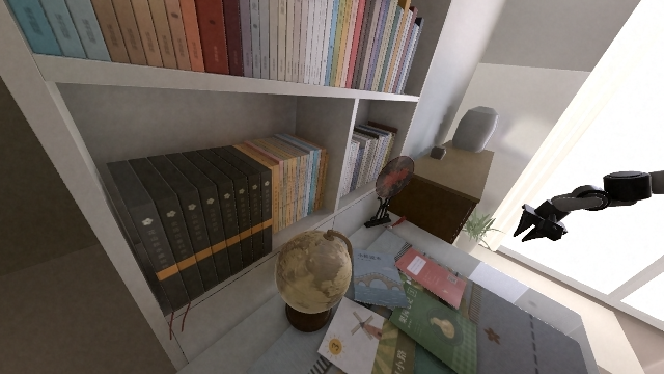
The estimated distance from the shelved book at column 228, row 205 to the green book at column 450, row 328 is 690 mm.
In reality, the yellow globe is 176 mm wide.
